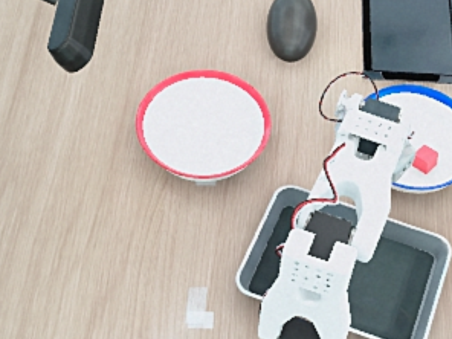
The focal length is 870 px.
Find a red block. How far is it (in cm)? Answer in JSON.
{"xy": [425, 156], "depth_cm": 95.2}
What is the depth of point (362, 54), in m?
1.052
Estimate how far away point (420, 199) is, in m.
0.953
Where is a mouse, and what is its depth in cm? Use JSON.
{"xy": [290, 41], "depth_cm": 101.8}
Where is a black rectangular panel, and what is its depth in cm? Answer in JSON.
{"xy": [420, 20], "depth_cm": 108.9}
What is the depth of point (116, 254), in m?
0.874
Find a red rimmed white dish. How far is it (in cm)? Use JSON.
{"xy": [219, 118], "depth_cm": 97.2}
